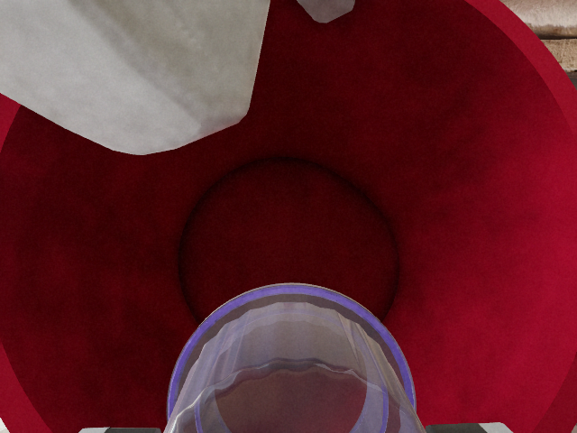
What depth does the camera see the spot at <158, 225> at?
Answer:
about 25.3 cm
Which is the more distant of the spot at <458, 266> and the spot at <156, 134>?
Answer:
the spot at <458, 266>
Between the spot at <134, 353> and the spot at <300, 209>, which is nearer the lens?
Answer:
the spot at <134, 353>
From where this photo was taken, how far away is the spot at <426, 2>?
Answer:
about 15.4 cm
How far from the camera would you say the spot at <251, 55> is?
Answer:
about 8.8 cm
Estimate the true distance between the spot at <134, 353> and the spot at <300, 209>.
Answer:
about 15.8 cm
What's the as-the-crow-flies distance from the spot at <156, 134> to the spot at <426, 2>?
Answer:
about 12.3 cm
